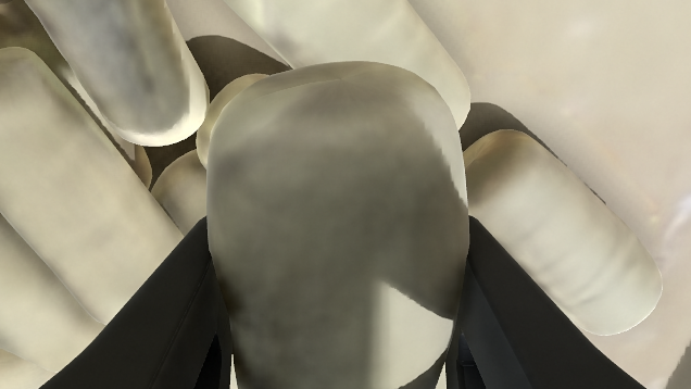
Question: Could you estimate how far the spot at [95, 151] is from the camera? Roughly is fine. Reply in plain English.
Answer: Looks like 0.15 metres.

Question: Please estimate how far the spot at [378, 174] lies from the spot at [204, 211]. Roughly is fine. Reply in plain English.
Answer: They're about 0.10 metres apart.

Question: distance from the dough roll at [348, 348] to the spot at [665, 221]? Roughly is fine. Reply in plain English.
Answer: Around 0.14 metres.

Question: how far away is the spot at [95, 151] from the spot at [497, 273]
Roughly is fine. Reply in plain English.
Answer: It's about 0.10 metres.

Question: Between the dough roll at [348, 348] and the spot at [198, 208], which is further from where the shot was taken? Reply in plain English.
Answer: The spot at [198, 208] lies farther out.

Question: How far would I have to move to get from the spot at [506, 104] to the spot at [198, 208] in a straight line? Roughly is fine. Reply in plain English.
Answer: About 0.07 metres.

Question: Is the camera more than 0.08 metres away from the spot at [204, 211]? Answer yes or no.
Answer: yes

